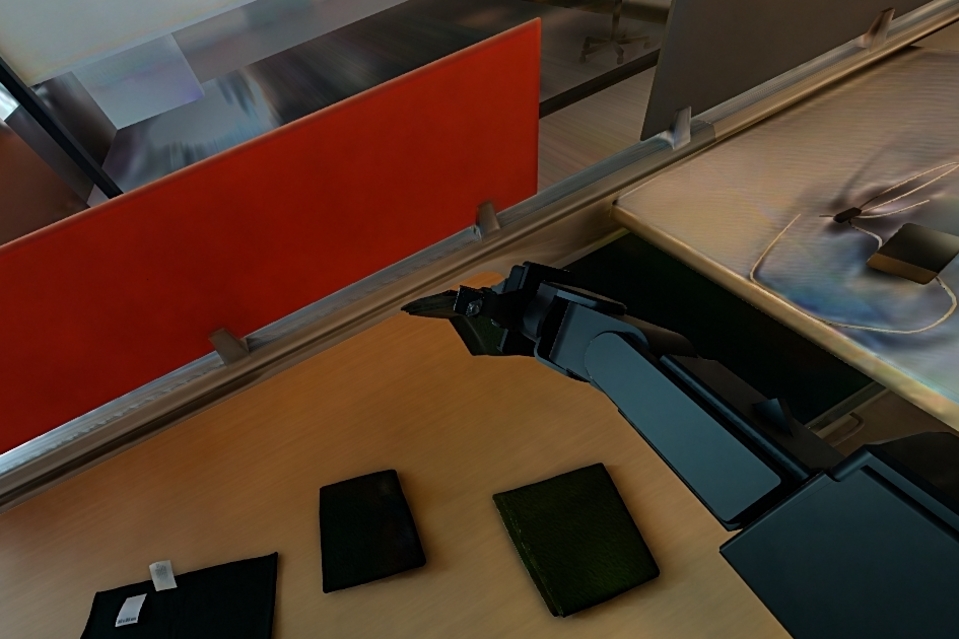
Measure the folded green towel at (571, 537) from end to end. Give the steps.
Actual size ≈ 15.8 cm
Edges: (522, 562), (627, 509)
Apparent size = sqrt((627 - 522)^2 + (562 - 509)^2) = 118 px
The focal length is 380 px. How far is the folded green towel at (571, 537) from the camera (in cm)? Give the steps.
Depth = focal length * actual size / apparent size = 380 * 15.8 / 118 = 50.9 cm
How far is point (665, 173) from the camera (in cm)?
91.6
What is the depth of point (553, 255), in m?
0.968
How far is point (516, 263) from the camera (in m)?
0.928
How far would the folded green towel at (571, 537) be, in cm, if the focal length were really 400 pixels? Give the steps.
Depth = focal length * actual size / apparent size = 400 * 15.8 / 118 = 53.6 cm
